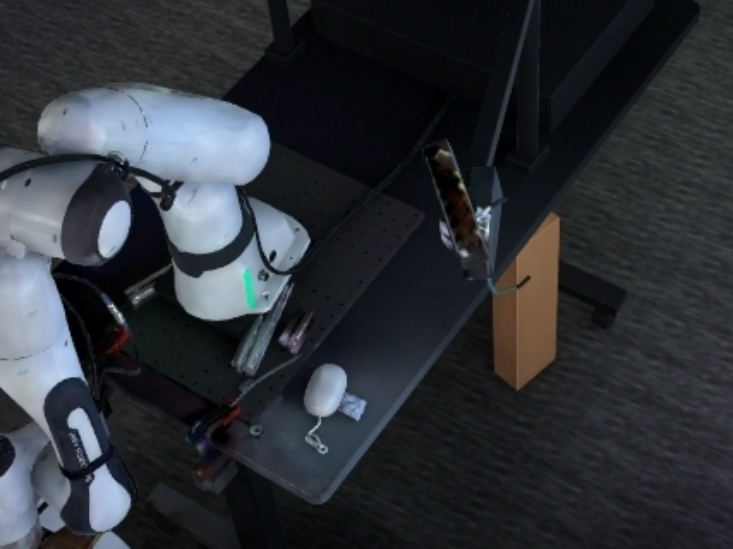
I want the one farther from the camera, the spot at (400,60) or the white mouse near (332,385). spot at (400,60)
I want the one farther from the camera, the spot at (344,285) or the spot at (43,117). spot at (344,285)
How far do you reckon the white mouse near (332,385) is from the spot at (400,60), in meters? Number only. 0.66
